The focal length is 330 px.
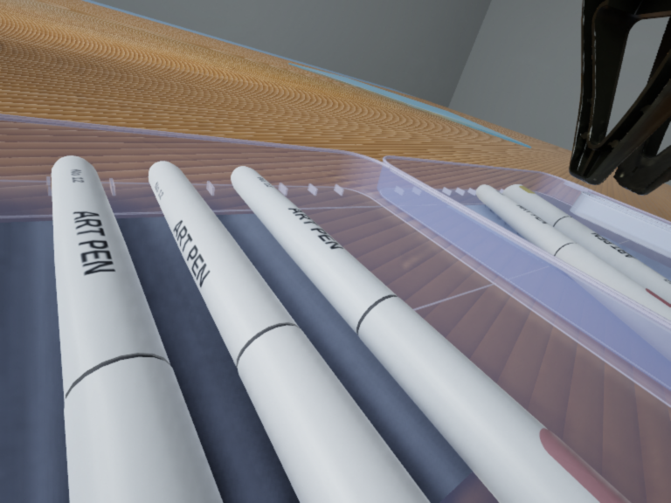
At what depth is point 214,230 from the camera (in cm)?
7.1

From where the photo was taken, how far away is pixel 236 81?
401mm

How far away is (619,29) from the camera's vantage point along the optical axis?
12.9 centimetres

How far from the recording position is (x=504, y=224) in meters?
0.17

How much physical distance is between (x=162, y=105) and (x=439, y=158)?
23.5 centimetres

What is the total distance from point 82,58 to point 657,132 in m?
0.39

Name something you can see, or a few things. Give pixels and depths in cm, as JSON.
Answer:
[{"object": "marker", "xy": [536, 230], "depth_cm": 15.1}]

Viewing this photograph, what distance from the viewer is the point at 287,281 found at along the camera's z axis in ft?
0.27

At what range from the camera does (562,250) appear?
0.14 meters

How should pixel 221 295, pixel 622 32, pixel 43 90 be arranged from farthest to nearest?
pixel 43 90
pixel 622 32
pixel 221 295

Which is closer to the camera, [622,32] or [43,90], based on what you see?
[622,32]

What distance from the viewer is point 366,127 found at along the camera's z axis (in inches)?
14.33

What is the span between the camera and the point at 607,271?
0.389 ft

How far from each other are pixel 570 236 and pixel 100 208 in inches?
7.68

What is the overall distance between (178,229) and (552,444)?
0.08 metres

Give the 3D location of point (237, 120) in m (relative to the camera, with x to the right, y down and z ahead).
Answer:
(-0.068, -0.091, 0.229)

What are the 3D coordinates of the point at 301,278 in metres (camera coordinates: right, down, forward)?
(-0.009, 0.007, 0.086)

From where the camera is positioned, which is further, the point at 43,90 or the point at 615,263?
the point at 43,90
